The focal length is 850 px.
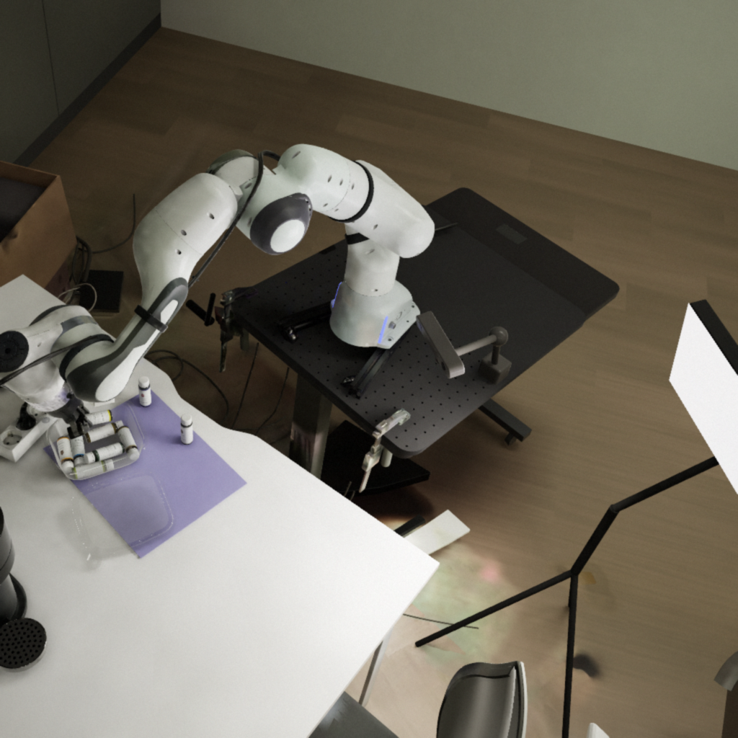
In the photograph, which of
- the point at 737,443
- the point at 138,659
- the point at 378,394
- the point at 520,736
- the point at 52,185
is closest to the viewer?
the point at 520,736

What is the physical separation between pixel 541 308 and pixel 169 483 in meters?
1.047

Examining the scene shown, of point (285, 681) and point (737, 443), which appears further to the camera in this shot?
point (737, 443)

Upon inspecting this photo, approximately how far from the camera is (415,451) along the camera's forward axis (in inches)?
70.15

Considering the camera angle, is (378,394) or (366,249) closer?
(366,249)

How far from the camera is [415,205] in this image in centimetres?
164.8

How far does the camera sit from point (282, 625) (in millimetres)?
1519

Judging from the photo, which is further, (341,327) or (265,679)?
(341,327)

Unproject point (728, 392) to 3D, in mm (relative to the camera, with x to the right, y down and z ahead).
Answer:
(651, 42, 1530)

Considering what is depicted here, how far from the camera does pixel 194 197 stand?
1362 millimetres

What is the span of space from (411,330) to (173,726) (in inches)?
40.67

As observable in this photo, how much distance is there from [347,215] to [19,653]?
94.0 cm

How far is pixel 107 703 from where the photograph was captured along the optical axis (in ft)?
4.553

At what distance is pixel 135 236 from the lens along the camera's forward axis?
1.383 metres

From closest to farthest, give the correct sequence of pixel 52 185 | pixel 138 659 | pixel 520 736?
pixel 520 736
pixel 138 659
pixel 52 185

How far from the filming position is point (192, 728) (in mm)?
1379

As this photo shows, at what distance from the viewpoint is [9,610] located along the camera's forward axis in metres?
1.428

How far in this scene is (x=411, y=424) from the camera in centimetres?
183.0

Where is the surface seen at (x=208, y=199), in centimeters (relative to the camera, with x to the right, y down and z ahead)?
(-25.8, -27.2, 136.4)

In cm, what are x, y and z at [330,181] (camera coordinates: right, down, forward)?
(-6.8, -32.9, 148.4)

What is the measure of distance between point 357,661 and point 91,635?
46.2 cm

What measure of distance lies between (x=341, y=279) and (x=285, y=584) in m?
0.841

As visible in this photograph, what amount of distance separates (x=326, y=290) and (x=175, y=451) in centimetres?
58.4
